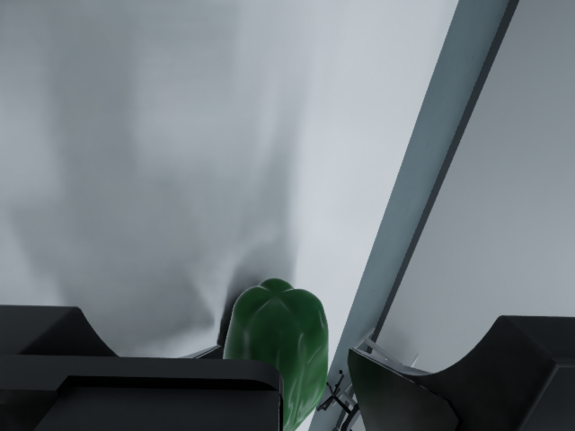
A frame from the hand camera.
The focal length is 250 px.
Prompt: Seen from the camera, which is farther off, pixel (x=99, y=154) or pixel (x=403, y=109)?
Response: Pixel (x=403, y=109).

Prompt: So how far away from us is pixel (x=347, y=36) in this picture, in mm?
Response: Approximately 147 millimetres.

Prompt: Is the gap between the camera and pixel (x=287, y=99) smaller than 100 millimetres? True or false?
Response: False.

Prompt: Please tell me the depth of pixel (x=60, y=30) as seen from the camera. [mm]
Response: Approximately 70 millimetres.

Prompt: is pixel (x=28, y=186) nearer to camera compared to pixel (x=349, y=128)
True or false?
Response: True.

